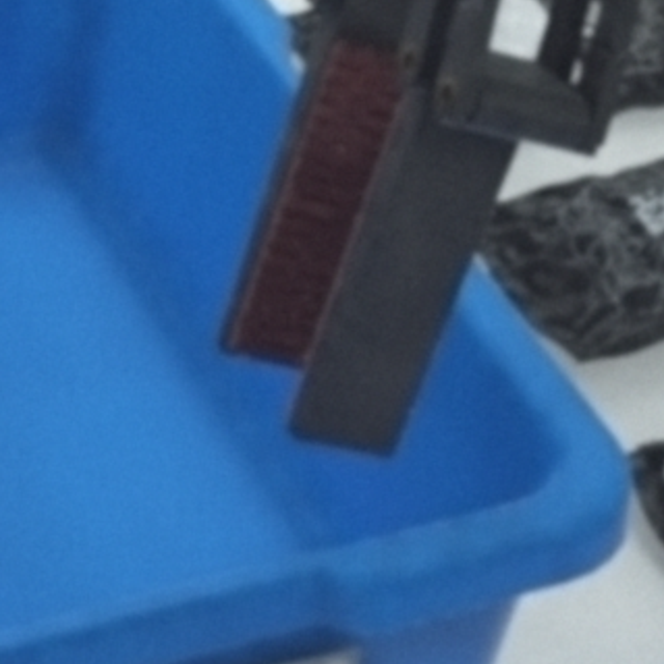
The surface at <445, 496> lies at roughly 32.8 inches from the camera.
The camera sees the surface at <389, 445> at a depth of 29.3 inches.
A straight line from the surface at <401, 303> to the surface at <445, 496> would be 4.4 inches long.
